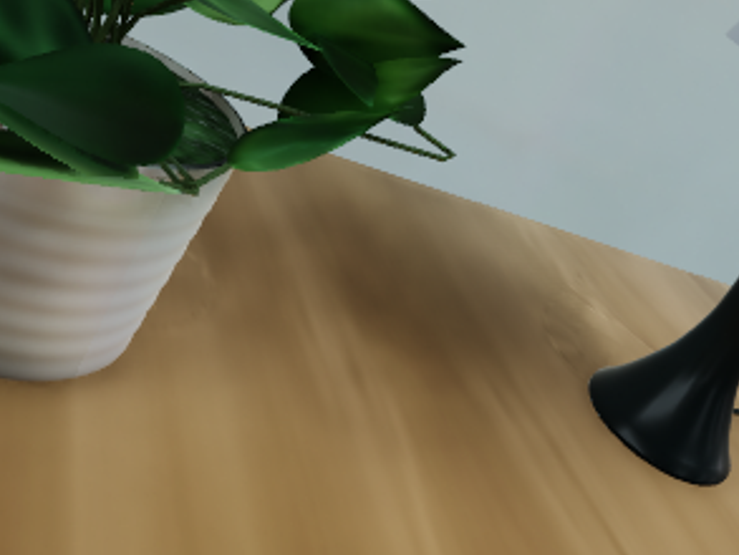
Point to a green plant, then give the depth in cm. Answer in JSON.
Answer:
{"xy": [44, 243], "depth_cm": 24.9}

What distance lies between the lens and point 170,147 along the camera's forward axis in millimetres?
225

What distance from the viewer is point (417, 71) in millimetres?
278

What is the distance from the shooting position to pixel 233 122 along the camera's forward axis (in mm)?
302

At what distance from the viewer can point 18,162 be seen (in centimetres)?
19.1

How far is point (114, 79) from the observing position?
0.208 meters

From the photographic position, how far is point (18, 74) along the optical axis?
19.1cm

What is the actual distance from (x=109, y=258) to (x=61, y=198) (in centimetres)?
2.7

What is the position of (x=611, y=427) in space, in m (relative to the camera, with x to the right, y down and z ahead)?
(0.136, 0.084, 0.422)

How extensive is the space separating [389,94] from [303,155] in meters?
0.046

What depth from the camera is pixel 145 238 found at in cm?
26.2

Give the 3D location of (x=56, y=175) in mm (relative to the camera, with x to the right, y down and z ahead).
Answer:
(-65, -21, 187)

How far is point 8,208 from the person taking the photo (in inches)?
9.47
